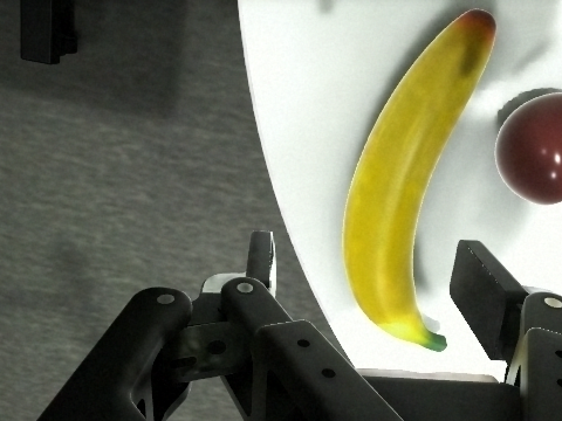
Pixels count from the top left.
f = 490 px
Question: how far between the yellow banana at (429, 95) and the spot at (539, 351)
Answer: 0.157 meters.

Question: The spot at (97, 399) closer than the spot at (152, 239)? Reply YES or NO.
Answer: YES.

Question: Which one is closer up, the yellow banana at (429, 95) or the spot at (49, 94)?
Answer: The yellow banana at (429, 95).

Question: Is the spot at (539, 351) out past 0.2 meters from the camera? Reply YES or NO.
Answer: NO.

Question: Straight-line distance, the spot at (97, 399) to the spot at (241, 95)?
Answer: 0.938 meters.

